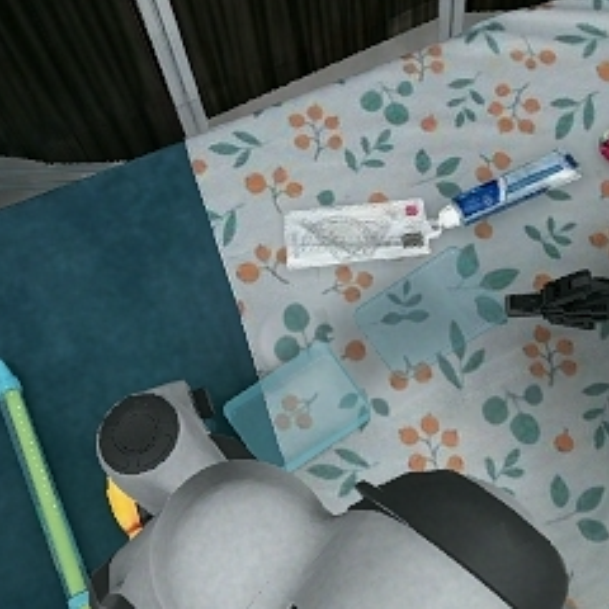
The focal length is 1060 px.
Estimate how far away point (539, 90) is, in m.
1.41
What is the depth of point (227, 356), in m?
1.28
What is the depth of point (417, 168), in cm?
136.8
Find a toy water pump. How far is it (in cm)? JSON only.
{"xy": [6, 381], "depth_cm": 124.9}
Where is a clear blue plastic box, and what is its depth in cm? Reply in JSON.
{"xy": [282, 422], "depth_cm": 123.5}
